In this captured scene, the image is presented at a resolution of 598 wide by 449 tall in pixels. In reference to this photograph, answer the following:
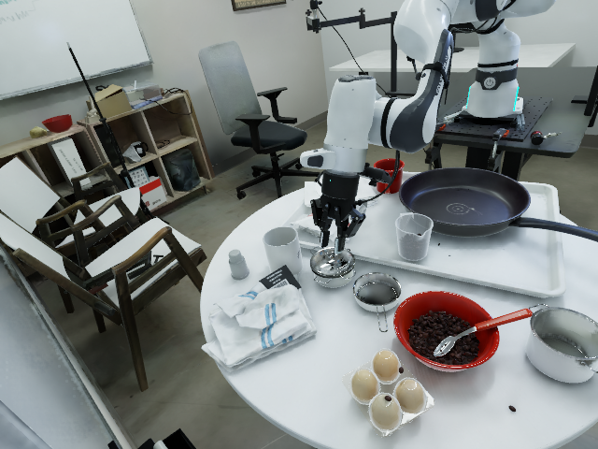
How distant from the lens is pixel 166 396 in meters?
1.46

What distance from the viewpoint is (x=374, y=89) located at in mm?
655

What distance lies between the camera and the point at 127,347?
1712 mm

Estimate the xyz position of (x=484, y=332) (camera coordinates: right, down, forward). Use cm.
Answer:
(31.3, 18.2, 59.7)

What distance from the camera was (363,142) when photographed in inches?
26.68

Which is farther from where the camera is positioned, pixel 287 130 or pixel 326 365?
pixel 287 130

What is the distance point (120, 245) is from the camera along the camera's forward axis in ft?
5.57

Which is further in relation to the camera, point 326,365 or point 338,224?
point 338,224

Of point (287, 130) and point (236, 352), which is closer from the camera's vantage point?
point (236, 352)

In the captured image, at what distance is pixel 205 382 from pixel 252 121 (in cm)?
152.0

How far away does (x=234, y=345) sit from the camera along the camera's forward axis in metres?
0.66

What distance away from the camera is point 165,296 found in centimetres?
198.7

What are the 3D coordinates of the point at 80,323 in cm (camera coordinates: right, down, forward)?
(-117.5, 53.1, 190.7)

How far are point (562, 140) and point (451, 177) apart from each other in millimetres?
335

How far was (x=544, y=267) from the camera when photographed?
2.426ft

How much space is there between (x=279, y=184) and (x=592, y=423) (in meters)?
2.34

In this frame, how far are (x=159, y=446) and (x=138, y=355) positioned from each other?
928mm
